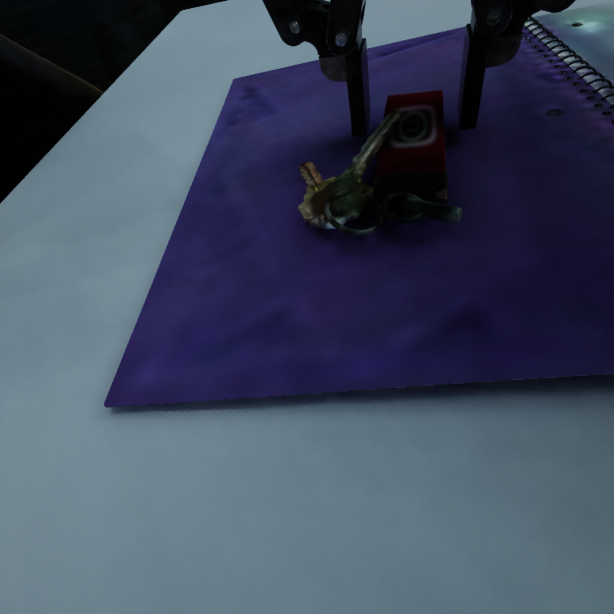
Need depth of the keys at x=421, y=146 from the camera. Use cm. Round it.
16
Need depth of the surface at x=297, y=461 from the camera. Use cm. Round it.
11
Need depth of the surface at x=196, y=382 from the camera. Use cm. Round it.
13
Need depth of the surface at x=561, y=442 from the camera. Use cm. Round it.
10
Need depth of the surface at x=441, y=276 from the camera. Use cm. Round it.
13
Need depth of the surface at x=430, y=280 from the camera. Use cm. Round it.
13
